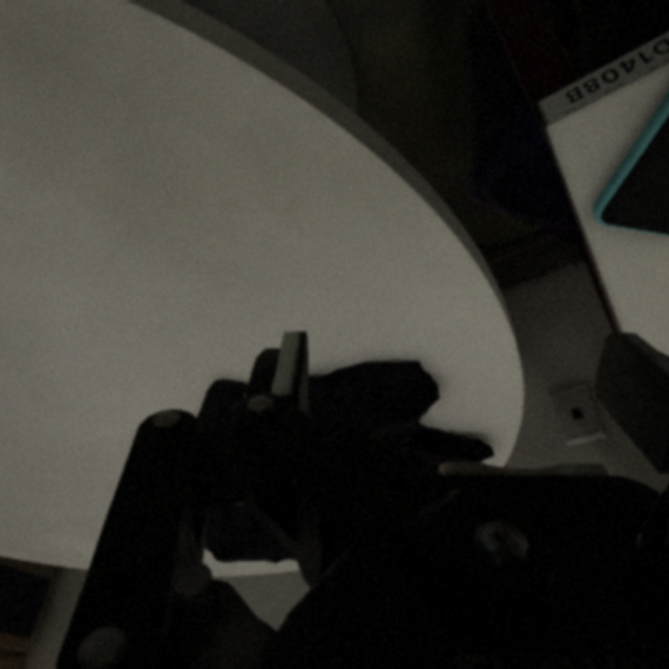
How far to the side of the end effector does the point at (x=100, y=283) lie?
Answer: Left 197 mm
The point at (x=13, y=14), left of the hand or right of it?
Answer: Left
how much distance between gripper fingers and the point at (x=166, y=171)
Answer: 202 mm
How far in front of the end effector tip, along its axis, is the point at (x=100, y=283)?
Answer: 192 mm
